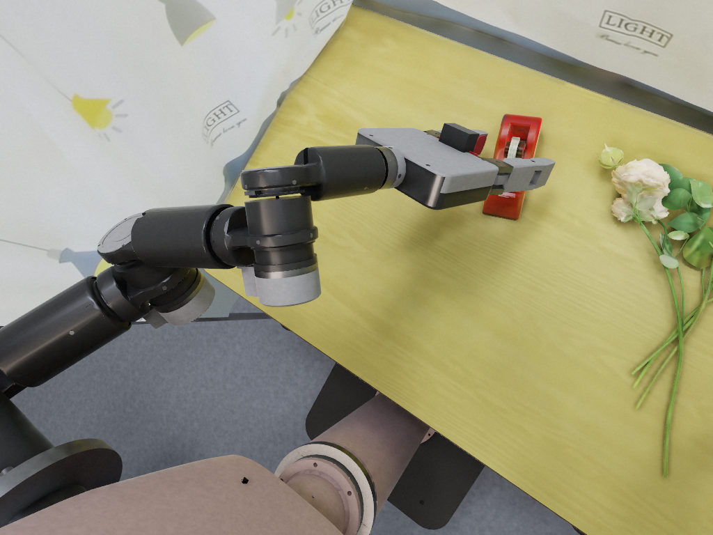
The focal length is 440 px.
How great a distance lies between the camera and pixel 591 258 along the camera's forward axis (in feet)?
2.227

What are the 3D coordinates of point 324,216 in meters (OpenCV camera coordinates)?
(-0.061, -0.095, 0.827)

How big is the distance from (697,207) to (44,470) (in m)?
0.839

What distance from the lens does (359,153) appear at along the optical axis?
1.421 ft

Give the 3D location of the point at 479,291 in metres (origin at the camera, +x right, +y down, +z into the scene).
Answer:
(0.203, 0.040, 0.727)

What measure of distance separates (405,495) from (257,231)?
1090mm

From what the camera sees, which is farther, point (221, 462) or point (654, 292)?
point (654, 292)

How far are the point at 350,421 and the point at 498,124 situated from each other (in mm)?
583

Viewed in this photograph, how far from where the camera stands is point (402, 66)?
80.5cm

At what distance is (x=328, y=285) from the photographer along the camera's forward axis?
0.812 metres

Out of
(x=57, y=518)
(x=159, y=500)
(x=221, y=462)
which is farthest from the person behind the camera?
(x=221, y=462)

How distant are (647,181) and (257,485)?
2.026 ft

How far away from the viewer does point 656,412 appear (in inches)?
24.97

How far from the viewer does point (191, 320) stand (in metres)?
0.570

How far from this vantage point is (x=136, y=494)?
0.373 metres

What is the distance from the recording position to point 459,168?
0.477m

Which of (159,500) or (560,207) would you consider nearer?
(159,500)
